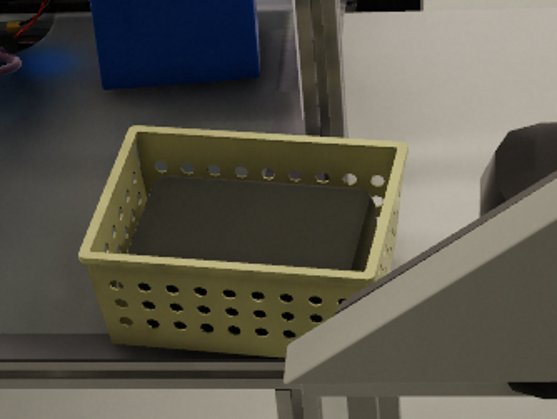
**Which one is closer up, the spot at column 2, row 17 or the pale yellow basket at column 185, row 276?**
When the spot at column 2, row 17 and the pale yellow basket at column 185, row 276 are compared by distance to the camera, the closer is the pale yellow basket at column 185, row 276.

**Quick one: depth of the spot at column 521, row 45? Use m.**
Looking through the camera, the spot at column 521, row 45 is about 2.03 m away.

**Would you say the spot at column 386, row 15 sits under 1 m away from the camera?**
No

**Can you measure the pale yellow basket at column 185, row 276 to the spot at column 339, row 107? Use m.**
distance from the pale yellow basket at column 185, row 276 to the spot at column 339, row 107 is roughly 0.22 m

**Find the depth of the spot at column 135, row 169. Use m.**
The camera's distance to the spot at column 135, row 169 comes out to 1.83 m.

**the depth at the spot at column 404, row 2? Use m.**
From where the picture was taken, the spot at column 404, row 2 is about 2.10 m away.

